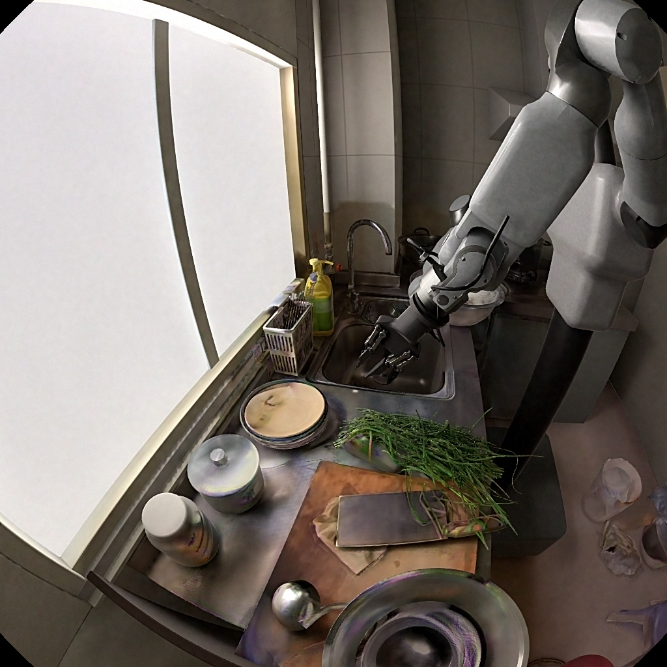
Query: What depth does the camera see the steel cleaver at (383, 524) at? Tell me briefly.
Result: Maybe 45.1 cm.
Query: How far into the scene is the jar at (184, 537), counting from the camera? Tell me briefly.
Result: The depth is 36.0 cm.
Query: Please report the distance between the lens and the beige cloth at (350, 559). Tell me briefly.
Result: It's roughly 40.6 cm from the lens.
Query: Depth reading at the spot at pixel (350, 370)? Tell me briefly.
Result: The camera is 118.8 cm from the spot at pixel (350, 370).
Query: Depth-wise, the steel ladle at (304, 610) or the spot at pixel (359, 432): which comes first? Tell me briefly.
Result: Pretty sure it's the steel ladle at (304, 610).
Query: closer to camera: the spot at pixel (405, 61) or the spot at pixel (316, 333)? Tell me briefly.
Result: The spot at pixel (316, 333) is closer.
